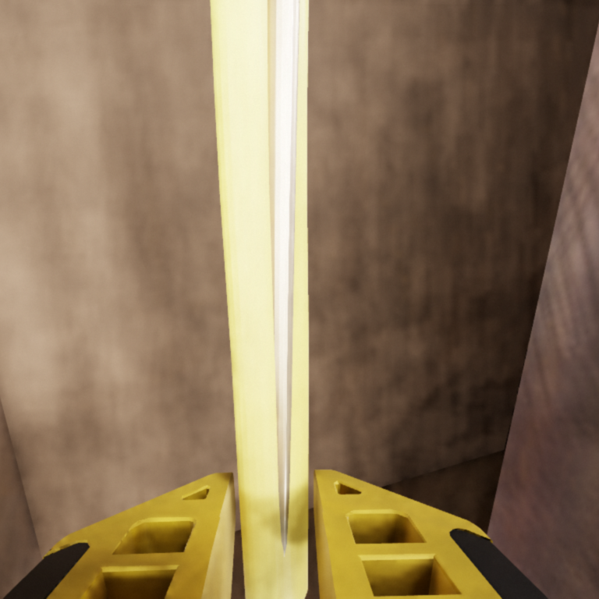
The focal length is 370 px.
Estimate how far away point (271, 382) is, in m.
0.07
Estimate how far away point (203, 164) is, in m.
0.19
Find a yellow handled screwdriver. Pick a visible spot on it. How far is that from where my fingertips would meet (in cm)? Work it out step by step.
Where the fingertips would meet: pixel (274, 484), depth ≈ 8.9 cm
Yellow handled screwdriver: pixel (246, 98), depth ≈ 5.6 cm
Forward = object depth − fingertip depth = 5.6 − 8.9 = -3.3 cm
Right of the fingertips ≈ -0.3 cm
Down from the fingertips ≈ -7.5 cm
Total distance = √(forward² + right² + down²) = √((-3.3)² + (-0.3)² + (-7.5)²) = 8.2 cm
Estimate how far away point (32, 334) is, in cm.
18.6
